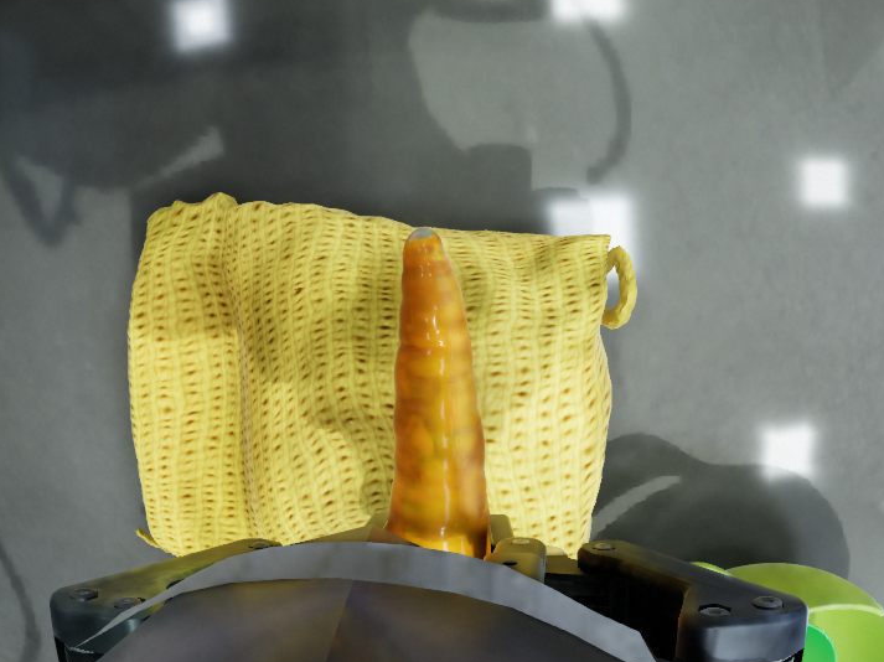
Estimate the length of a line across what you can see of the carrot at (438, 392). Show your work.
Physical size: about 2.2 cm
Edge pixels: (394, 390), (477, 394)
Size in the image = sqrt((477 - 394)^2 + (394 - 390)^2) = 83 px
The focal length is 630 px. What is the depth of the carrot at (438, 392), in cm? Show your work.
Distance from the camera = focal length * physical size / size in the image = 630 * 2.2 / 83 = 16.7 cm
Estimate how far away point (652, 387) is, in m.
0.286
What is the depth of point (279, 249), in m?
0.220
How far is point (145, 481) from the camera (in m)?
0.263
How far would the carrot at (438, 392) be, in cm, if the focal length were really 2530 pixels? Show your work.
Distance from the camera = focal length * physical size / size in the image = 2530 * 2.2 / 83 = 67.1 cm
